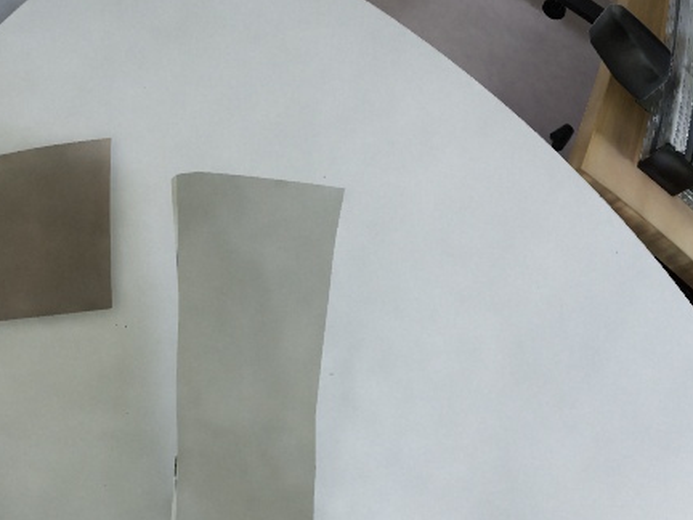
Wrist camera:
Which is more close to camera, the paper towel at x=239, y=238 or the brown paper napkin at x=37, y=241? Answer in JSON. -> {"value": "paper towel"}
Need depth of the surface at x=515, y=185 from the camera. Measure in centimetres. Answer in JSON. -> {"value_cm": 29.1}
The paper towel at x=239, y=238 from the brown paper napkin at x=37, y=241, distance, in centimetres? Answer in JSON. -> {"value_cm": 19.8}
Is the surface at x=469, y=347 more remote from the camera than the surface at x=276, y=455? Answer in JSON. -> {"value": true}
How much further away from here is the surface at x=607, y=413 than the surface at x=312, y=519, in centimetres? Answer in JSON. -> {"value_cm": 17.2}
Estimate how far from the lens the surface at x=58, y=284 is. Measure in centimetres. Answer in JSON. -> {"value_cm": 24.2}
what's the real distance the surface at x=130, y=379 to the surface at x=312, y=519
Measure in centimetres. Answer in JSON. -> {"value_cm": 18.0}
